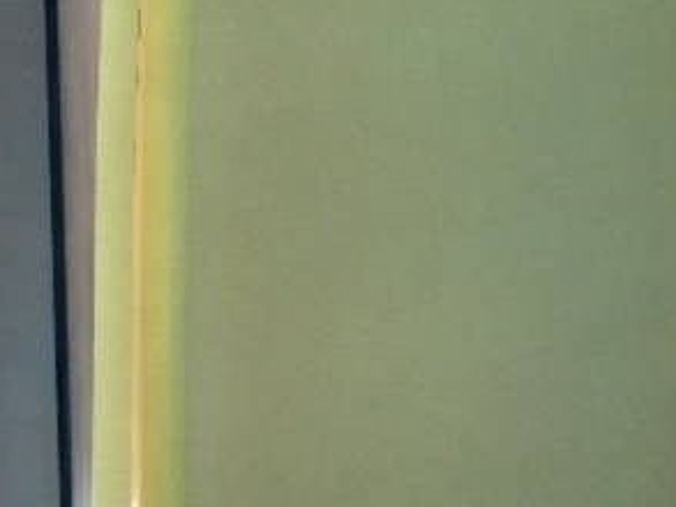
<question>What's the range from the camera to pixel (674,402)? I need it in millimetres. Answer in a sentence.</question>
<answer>Pixel (674,402) appears at a camera distance of 65 mm.</answer>
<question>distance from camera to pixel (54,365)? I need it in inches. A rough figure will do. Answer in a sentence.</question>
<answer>Pixel (54,365) lies at roughly 44 in from the camera.</answer>
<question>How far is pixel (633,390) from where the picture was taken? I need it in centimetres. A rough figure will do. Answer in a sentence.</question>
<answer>The distance between the lens and pixel (633,390) is 6 cm.</answer>
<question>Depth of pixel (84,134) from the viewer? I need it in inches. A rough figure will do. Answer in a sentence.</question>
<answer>The distance from the camera to pixel (84,134) is 42 in.</answer>
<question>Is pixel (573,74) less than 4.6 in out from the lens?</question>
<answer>Yep.</answer>
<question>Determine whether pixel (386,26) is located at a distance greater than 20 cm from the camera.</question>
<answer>Nope.</answer>
